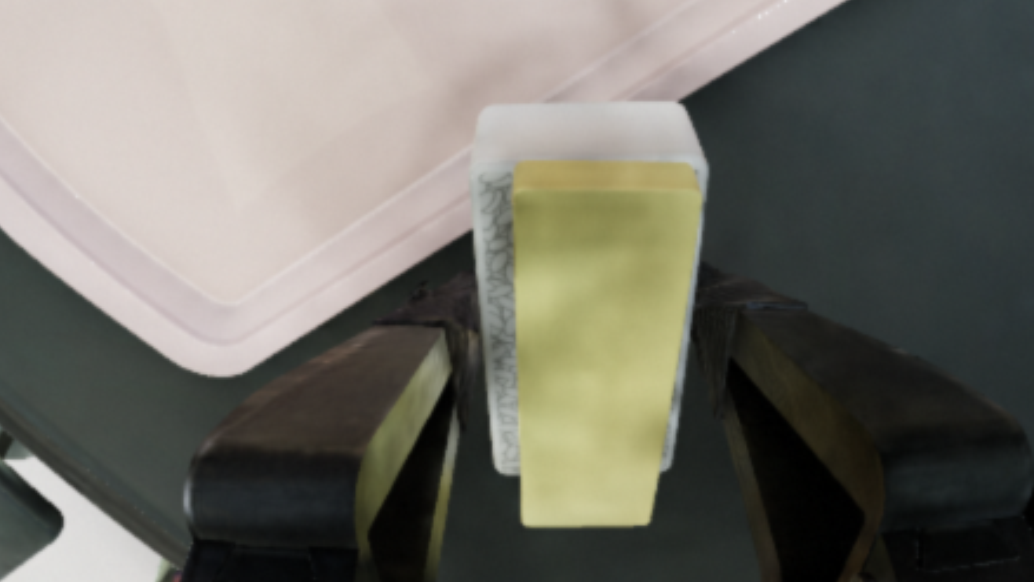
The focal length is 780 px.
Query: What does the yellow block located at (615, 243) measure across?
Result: 26 millimetres.
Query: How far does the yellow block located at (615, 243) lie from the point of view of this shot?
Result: 109 millimetres.
